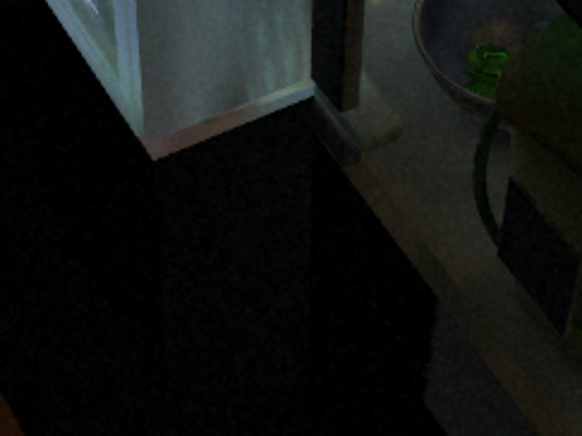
The distance between the lens and the surface at (180, 353) is 1.73 meters.
The surface at (298, 255) sits 1.71 meters from the camera.
Of the surface at (446, 338) and the surface at (312, 288), the one nearer the lens is the surface at (446, 338).
